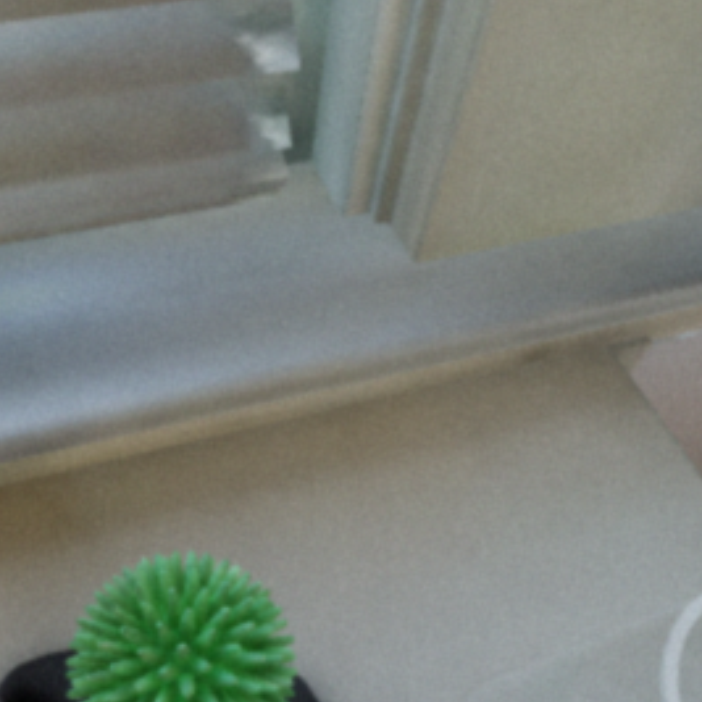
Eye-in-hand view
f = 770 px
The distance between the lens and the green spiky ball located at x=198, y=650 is one hundred seventeen millimetres.
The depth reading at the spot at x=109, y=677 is one hundred thirteen millimetres.
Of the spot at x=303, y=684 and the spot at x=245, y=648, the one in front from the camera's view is the spot at x=245, y=648.
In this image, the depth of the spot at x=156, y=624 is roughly one hundred seventeen millimetres.
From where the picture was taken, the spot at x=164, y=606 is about one hundred twenty-three millimetres away.
